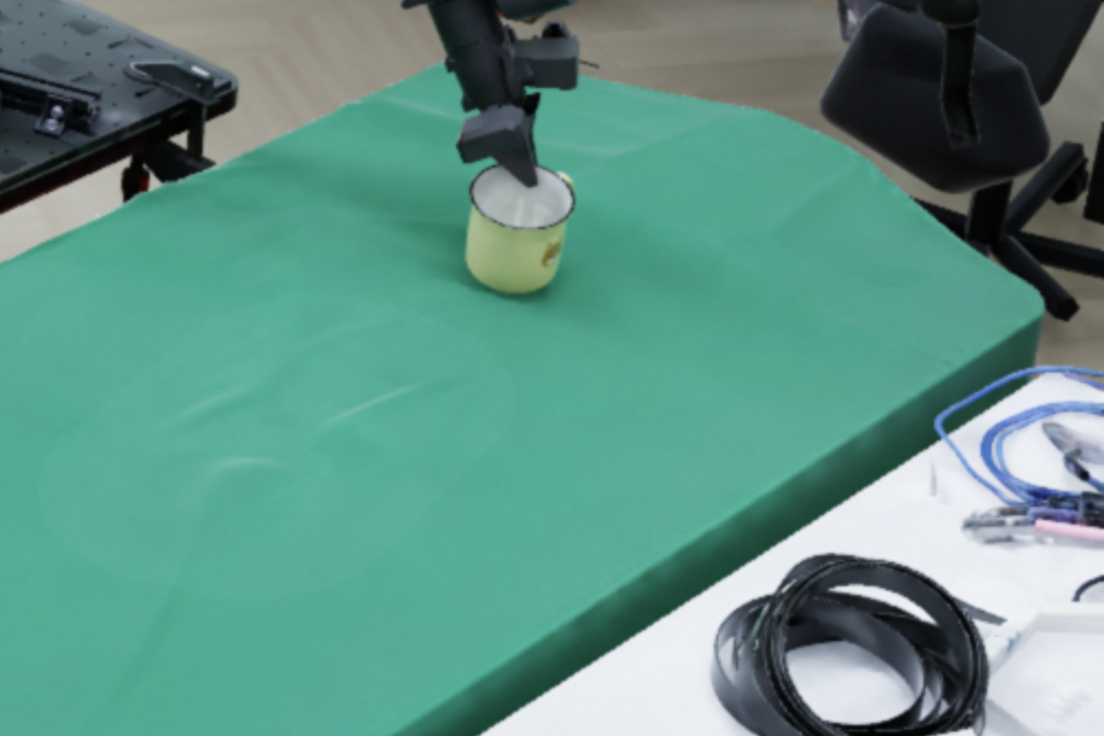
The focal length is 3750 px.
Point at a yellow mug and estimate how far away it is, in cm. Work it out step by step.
Location: (518, 241)
Opposite edges: (515, 292), (523, 185)
Apparent size = √((523 − 515)² + (292 − 185)²) = 107 px
Physical size ≈ 10.4 cm
Distance = focal length × physical size ÷ apparent size = 3750 × 10.4 ÷ 107 = 364.5 cm
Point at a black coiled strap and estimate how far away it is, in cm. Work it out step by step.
Location: (801, 609)
Opposite edges: (716, 637), (989, 683)
Apparent size = √((989 − 716)² + (683 − 637)²) = 277 px
Physical size ≈ 22.7 cm
Distance = focal length × physical size ÷ apparent size = 3750 × 22.7 ÷ 277 = 307.3 cm
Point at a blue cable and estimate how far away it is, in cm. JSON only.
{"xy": [1030, 492], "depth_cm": 324.5}
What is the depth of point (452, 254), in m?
3.477
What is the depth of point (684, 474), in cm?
318.3
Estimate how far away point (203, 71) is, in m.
3.587
